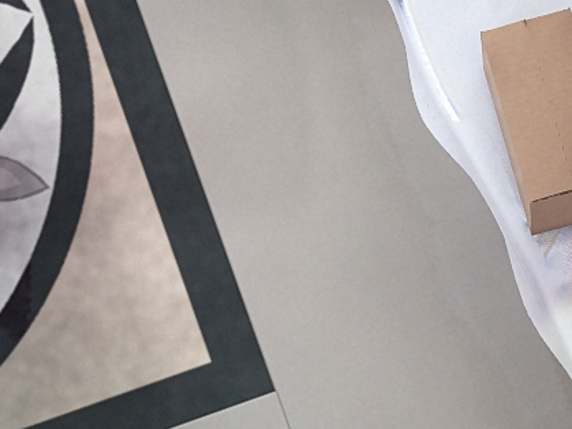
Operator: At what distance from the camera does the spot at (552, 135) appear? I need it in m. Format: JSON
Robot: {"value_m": 4.41}
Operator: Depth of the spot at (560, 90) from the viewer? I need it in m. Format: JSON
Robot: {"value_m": 4.43}
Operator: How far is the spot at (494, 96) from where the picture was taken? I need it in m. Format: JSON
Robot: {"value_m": 4.51}
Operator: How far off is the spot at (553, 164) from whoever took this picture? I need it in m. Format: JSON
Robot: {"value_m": 4.40}
